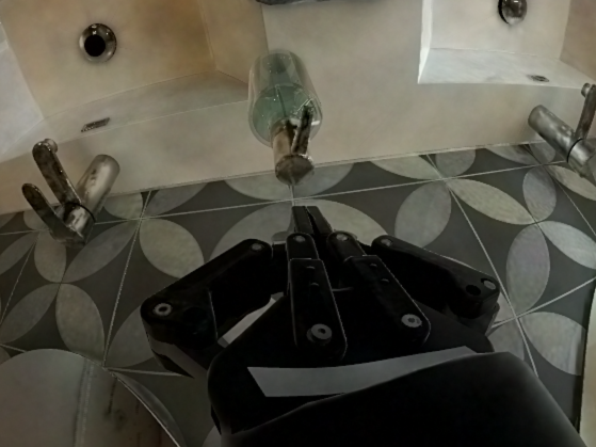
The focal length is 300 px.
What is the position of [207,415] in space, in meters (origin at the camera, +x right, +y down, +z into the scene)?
(-0.077, 0.179, 0.232)

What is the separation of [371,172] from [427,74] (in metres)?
0.170

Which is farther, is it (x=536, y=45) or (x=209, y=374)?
(x=536, y=45)

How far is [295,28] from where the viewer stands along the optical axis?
0.292 meters

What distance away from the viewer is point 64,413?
20.7cm

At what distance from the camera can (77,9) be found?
0.297m

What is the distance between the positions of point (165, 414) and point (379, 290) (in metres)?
0.261

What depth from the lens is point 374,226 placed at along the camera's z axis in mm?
365

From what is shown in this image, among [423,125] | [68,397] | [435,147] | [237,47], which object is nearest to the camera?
[68,397]

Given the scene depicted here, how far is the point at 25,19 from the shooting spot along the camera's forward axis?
27.2cm

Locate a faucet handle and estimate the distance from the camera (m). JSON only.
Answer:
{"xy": [63, 228], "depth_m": 0.281}

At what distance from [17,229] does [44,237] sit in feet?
0.351

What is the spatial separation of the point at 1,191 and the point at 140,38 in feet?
1.392

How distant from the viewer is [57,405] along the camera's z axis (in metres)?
0.210

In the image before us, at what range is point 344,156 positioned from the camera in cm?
44.1

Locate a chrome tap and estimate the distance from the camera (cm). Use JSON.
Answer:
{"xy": [97, 173], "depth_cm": 35.3}

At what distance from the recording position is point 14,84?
336mm

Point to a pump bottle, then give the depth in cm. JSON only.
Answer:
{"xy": [268, 89], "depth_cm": 23.7}

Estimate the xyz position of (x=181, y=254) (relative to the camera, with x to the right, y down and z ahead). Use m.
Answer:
(-0.144, 0.041, 0.357)

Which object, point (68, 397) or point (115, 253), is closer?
point (68, 397)
